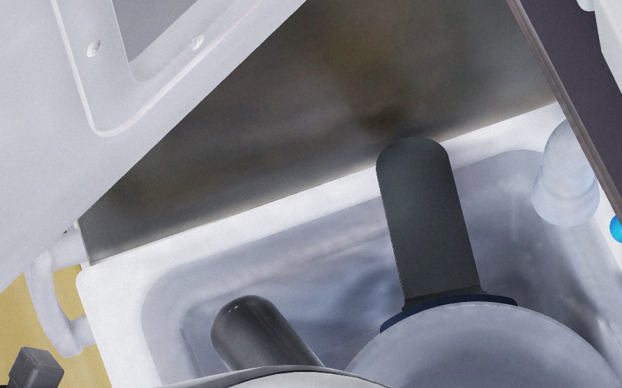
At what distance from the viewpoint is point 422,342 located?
0.868 metres

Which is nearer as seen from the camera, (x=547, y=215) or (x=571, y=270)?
(x=547, y=215)

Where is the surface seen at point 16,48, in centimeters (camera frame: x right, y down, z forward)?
(-7.7, -3.8, 57.2)

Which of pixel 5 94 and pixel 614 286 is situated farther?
pixel 614 286

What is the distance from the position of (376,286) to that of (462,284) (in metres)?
0.070

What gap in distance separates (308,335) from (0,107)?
1.175 feet

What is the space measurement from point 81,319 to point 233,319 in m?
0.196

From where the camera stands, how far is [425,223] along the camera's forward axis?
0.860 metres

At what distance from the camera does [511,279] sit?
943 millimetres

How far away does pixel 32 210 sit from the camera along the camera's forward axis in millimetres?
631

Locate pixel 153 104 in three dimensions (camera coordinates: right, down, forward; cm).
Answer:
(-4.7, -2.7, 64.6)

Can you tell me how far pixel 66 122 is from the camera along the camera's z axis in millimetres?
616

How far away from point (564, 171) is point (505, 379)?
0.191 m

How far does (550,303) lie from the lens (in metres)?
0.919

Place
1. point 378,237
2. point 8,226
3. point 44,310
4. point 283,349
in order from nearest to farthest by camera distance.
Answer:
point 8,226 < point 283,349 < point 378,237 < point 44,310

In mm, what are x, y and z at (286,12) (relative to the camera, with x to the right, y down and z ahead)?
(-8, -57, 683)

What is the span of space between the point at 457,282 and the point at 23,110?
11.61 inches

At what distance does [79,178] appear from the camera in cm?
64.2

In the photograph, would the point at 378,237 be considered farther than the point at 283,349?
Yes

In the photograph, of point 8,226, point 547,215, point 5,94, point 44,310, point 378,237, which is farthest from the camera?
point 44,310

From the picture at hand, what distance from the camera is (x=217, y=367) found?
915 millimetres

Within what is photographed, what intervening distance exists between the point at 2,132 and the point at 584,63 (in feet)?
0.621

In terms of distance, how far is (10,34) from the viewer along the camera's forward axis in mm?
565
